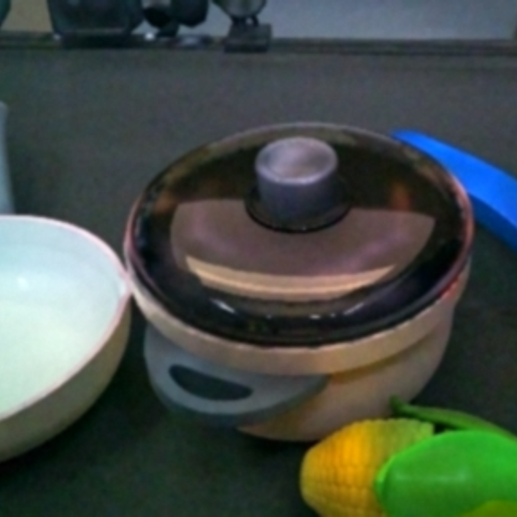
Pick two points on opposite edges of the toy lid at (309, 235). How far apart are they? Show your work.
True size ≈ 11.5 cm
Opposite edges: (125, 235), (473, 235)
Apparent size = 473 - 125 = 348 px
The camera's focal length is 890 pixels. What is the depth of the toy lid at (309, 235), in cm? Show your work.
Depth = focal length · true size / apparent size = 890 · 11.5 / 348 = 29.4 cm
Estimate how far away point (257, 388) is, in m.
0.260
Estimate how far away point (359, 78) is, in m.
0.491
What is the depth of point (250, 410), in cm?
25.4
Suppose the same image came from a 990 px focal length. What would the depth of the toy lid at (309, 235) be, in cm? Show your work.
Depth = focal length · true size / apparent size = 990 · 11.5 / 348 = 32.7 cm
